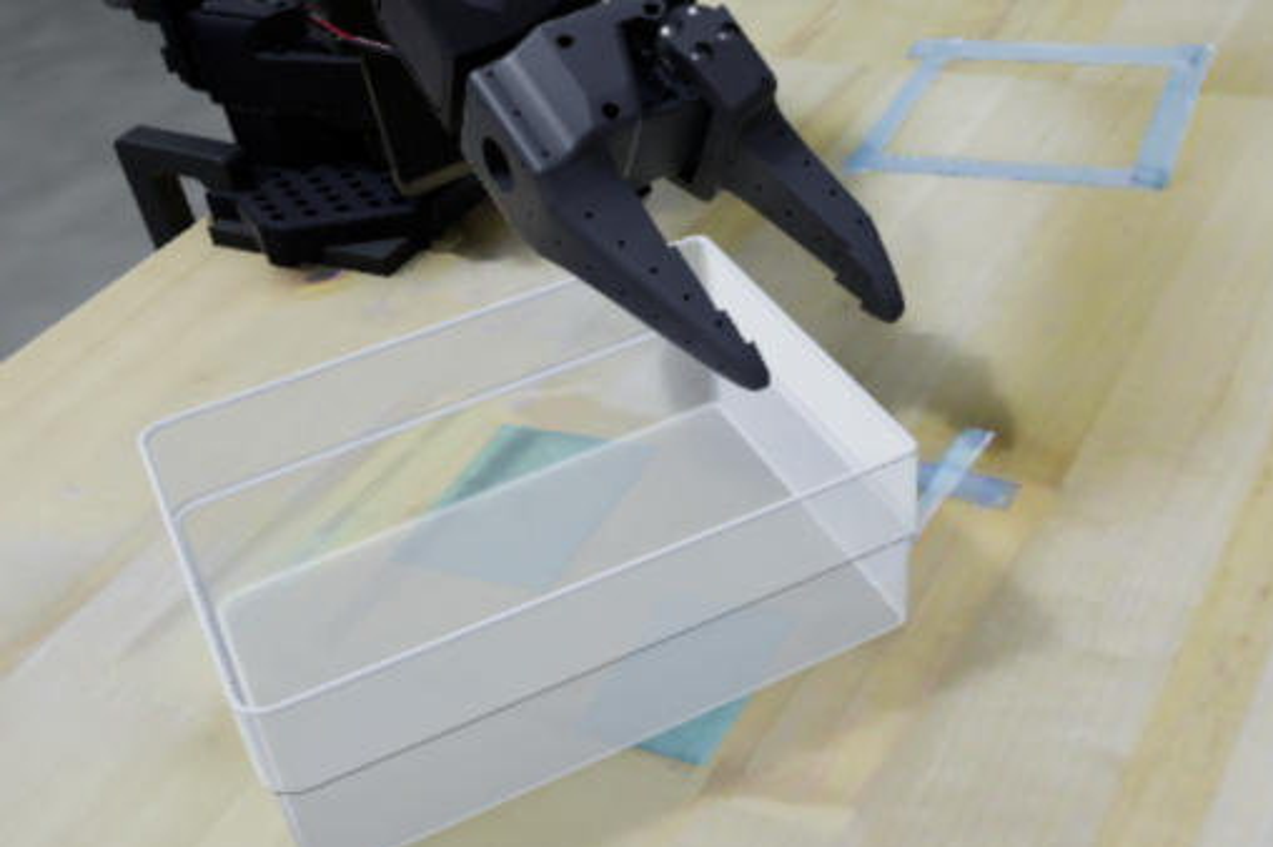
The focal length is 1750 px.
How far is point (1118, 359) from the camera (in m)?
0.485
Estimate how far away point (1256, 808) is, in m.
0.356
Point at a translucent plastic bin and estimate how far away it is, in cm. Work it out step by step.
Pixel: (457, 537)
Endpoints: (213, 659), (894, 419)
Apparent span = √((894 − 213)² + (659 − 419)²) = 722 px
Physical span ≈ 17.9 cm
Depth = focal length × physical span / apparent span = 1750 × 17.9 / 722 = 43.4 cm
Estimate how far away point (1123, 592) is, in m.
0.411
